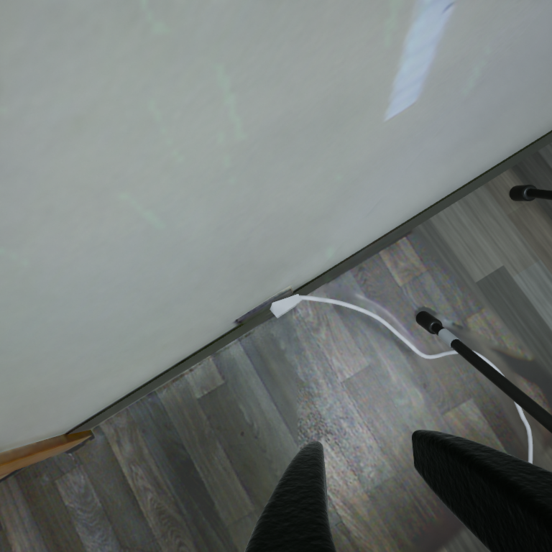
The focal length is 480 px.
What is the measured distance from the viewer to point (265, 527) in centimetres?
9.5

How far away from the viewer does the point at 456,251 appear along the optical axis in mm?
979

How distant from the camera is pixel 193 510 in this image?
37.06 inches

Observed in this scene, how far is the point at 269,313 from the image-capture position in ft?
3.113

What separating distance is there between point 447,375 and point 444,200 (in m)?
0.339

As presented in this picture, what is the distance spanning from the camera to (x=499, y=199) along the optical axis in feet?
3.245

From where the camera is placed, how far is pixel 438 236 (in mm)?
988

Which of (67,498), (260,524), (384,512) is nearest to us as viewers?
(260,524)

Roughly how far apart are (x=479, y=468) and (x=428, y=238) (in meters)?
0.922

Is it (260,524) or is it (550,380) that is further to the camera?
(550,380)

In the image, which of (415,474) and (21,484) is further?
(21,484)

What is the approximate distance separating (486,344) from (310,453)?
35.78 inches

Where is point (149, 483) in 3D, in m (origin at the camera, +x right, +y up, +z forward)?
(-0.251, -0.413, 0.958)

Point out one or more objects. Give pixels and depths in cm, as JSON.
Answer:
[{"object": "white power plug", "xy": [287, 302], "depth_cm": 83.5}]

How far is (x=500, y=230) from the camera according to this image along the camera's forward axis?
0.978 meters

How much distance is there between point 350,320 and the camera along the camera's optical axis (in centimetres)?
97.5

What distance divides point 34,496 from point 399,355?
791 mm

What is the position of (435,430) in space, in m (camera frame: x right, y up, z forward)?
(0.308, -0.297, 0.925)
